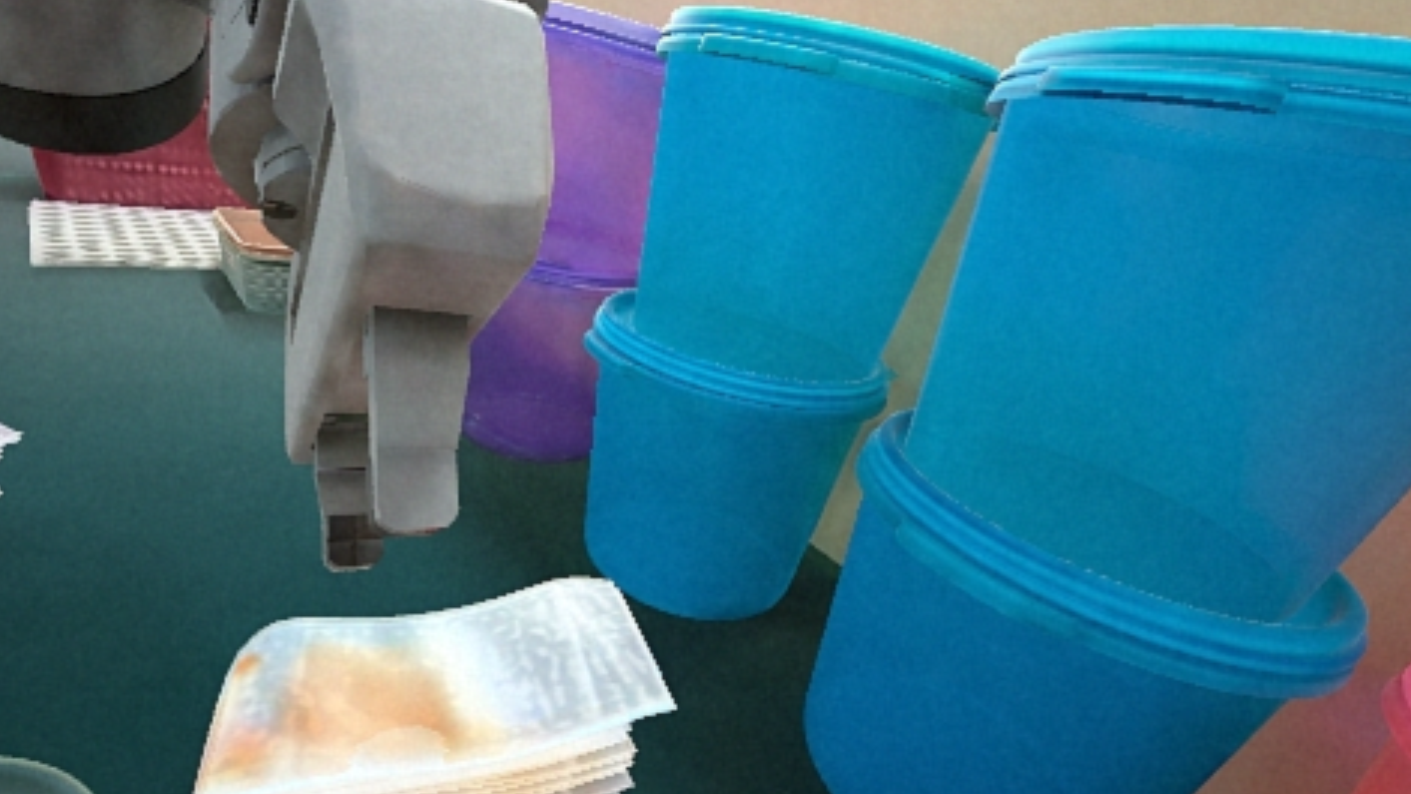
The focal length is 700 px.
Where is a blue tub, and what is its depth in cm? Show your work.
Pixel: (768, 277)
Edge pixels: (769, 377), (834, 54)
Size in pixels = √((834 − 769)² + (377 − 54)²) = 329 px
Actual size ≈ 17.0 cm
Depth = focal length × actual size / size in pixels = 700 × 17.0 / 329 = 36.2 cm
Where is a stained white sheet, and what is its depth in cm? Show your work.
Pixel: (295, 687)
Edge pixels: (219, 717), (643, 644)
Size in pixels = √((643 − 219)² + (717 − 644)²) = 430 px
Actual size ≈ 19.7 cm
Depth = focal length × actual size / size in pixels = 700 × 19.7 / 430 = 32.1 cm
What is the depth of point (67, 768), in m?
0.325
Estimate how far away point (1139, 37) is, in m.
0.230
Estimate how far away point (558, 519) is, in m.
0.595
